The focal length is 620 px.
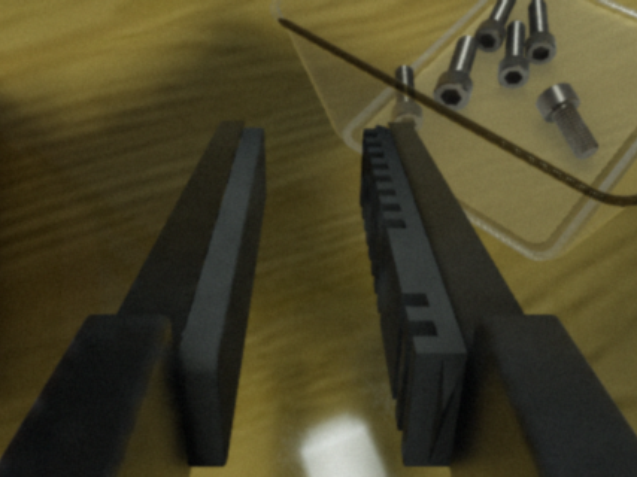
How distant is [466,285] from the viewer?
54 mm

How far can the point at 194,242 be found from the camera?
6.0 centimetres

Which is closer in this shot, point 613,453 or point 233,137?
point 613,453

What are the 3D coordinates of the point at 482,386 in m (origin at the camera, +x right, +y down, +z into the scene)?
(0.011, 0.010, 0.042)

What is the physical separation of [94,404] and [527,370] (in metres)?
0.026

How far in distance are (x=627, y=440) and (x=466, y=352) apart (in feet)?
0.046

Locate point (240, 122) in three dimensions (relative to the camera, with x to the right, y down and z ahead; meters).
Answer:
(-0.012, -0.017, 0.093)

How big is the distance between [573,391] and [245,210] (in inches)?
1.58

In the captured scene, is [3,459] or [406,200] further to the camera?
[406,200]

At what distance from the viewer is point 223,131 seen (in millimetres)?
89

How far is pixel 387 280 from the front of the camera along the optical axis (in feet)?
0.208

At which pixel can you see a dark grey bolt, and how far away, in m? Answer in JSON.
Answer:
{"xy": [543, 40], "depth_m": 0.205}

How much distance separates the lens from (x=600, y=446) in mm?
33

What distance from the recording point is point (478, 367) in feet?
0.142

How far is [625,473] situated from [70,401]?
0.030 metres

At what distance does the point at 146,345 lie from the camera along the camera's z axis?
4.0 centimetres

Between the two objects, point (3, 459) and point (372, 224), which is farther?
point (372, 224)

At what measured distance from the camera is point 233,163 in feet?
0.261
